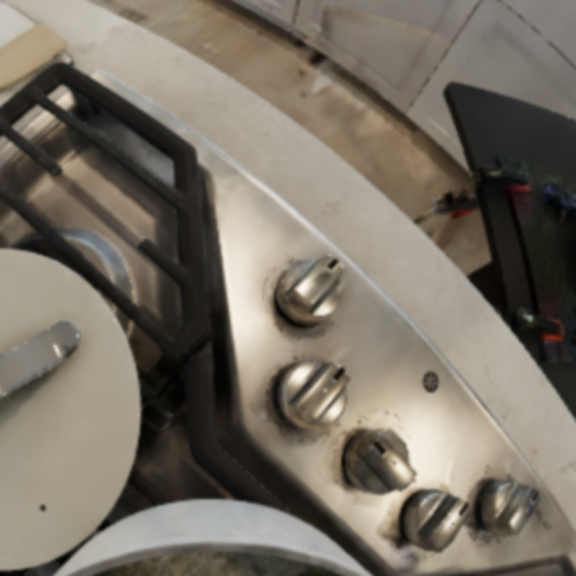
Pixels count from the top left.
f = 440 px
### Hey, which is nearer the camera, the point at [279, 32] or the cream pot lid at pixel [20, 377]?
cream pot lid at pixel [20, 377]

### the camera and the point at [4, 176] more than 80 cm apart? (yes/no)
No.

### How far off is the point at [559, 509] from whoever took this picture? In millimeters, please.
312

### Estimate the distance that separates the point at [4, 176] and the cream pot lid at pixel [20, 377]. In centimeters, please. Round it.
20

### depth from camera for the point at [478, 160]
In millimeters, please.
609

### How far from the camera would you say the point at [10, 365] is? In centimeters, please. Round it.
20

